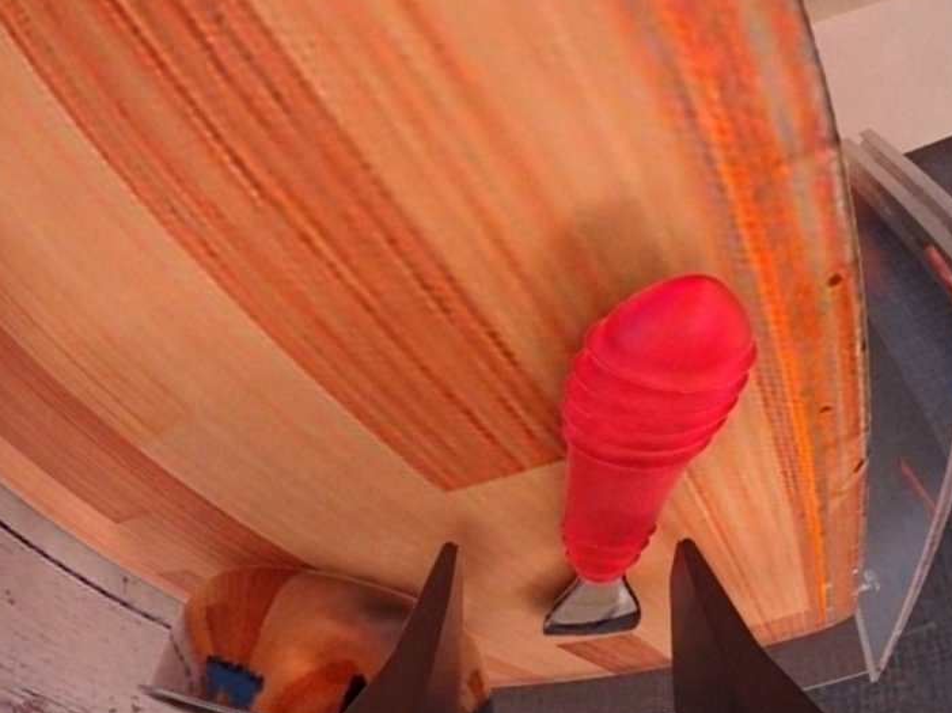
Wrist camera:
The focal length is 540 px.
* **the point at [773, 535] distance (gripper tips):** 56 mm
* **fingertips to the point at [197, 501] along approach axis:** 15 mm
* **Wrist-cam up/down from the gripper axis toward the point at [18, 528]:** down
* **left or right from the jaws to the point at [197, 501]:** left
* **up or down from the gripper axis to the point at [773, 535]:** down
